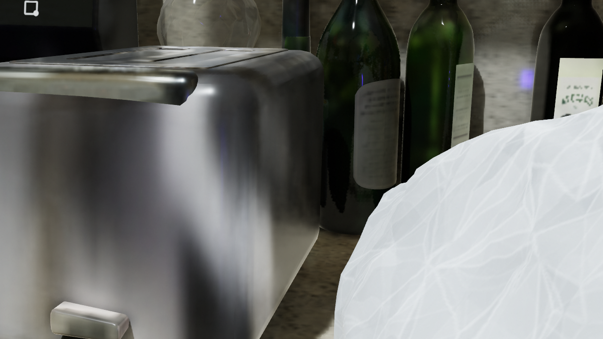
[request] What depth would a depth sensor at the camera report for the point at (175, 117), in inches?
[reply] 13.6 inches
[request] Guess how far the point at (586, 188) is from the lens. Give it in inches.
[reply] 9.1 inches
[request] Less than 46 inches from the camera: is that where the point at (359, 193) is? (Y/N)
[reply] Y
